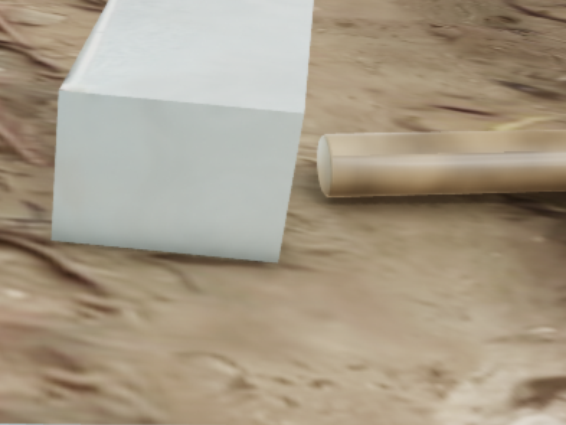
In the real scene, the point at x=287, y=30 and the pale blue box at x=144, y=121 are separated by 4 inches, point to point.
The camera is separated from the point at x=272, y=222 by 17 inches.
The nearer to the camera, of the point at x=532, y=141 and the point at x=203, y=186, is the point at x=203, y=186.
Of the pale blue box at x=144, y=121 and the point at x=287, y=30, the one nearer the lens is the pale blue box at x=144, y=121.
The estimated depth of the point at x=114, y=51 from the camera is 18 inches.
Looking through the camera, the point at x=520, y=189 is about 19 inches away.
